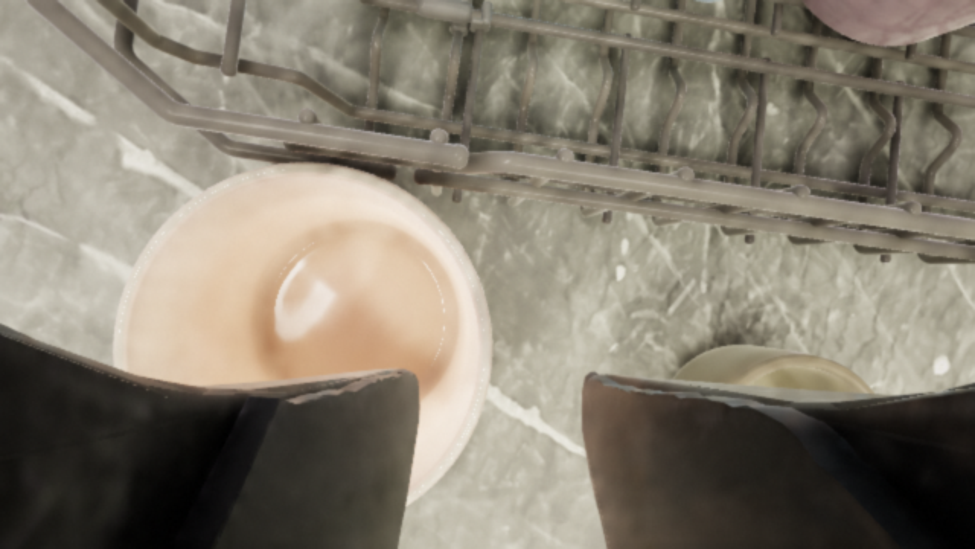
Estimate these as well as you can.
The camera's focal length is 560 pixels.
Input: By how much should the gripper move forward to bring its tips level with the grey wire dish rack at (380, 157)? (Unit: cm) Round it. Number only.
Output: 6
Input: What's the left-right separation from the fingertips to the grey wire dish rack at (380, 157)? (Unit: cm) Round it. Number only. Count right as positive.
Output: -3
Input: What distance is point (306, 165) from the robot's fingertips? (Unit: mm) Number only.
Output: 70
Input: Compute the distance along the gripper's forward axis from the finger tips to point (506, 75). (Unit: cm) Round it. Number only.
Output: 16
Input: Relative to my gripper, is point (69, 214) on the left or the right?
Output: left
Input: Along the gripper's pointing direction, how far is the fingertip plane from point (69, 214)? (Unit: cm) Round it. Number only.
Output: 12
